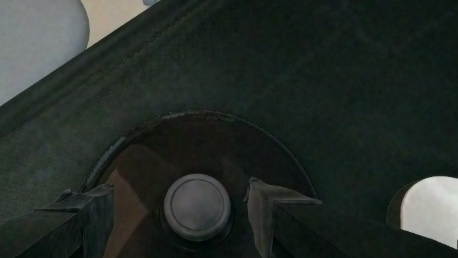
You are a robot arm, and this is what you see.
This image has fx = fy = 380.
What distance lies between pixel 350,115 and the tips of the gripper?
1: 2cm
2: 12cm
3: 3cm
4: 6cm
2
What distance lies between pixel 451,108 and the tips of the gripper?
1: 17cm
2: 11cm
3: 25cm
1
